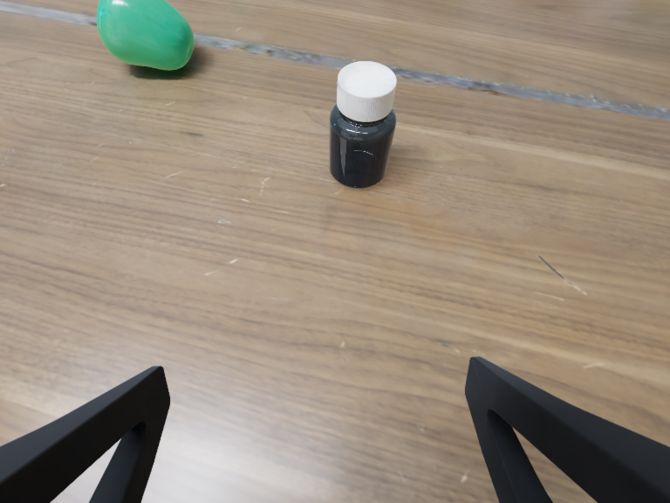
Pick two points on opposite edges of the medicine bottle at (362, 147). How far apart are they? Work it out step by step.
Physical size ≈ 4.5 cm
Opposite edges: (329, 144), (390, 150)
Size in the image = √((390 − 329)² + (150 − 144)²) = 61 px
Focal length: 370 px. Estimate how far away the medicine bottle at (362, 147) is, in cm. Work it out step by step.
Depth = focal length × physical size ÷ size in the image = 370 × 4.5 ÷ 61 = 27.3 cm
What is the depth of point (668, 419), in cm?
20.9
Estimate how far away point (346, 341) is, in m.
0.228
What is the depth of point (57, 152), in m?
0.303
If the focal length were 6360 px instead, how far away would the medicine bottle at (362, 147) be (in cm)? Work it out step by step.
Depth = focal length × physical size ÷ size in the image = 6360 × 4.5 ÷ 61 = 469.2 cm
